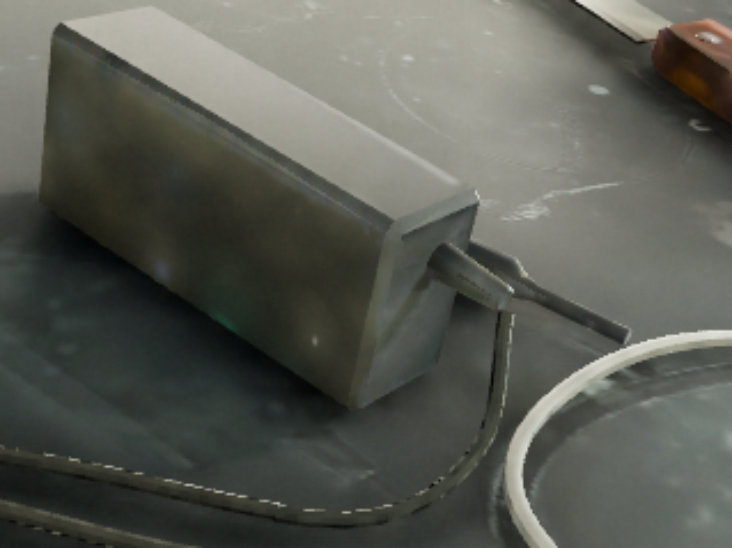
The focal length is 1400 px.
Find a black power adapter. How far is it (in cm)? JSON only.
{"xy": [352, 285], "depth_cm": 25.4}
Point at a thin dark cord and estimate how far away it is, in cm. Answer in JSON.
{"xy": [237, 507], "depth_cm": 23.3}
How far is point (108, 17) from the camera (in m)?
0.287
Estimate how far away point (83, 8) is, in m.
0.389
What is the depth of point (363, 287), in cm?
25.3
